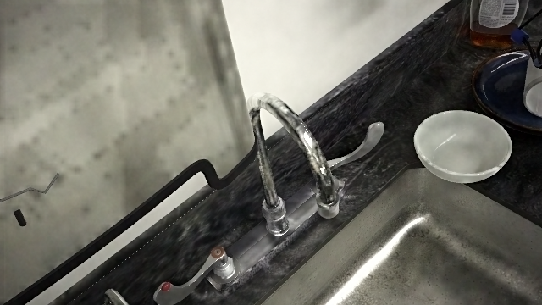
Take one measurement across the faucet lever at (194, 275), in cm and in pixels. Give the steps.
Physical size ≈ 11.1 cm
Edges: (155, 302), (226, 255)
Size in the image = √((226 - 155)² + (302 - 255)²) = 85 px
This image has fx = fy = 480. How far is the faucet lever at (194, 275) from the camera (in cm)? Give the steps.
Distance = focal length × physical size / size in the image = 480 × 11.1 / 85 = 62.7 cm
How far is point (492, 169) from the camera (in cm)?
67.3
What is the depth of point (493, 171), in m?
0.674
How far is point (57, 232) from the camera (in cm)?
27.2
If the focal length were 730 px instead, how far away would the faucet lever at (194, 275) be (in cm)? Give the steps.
Distance = focal length × physical size / size in the image = 730 × 11.1 / 85 = 95.3 cm
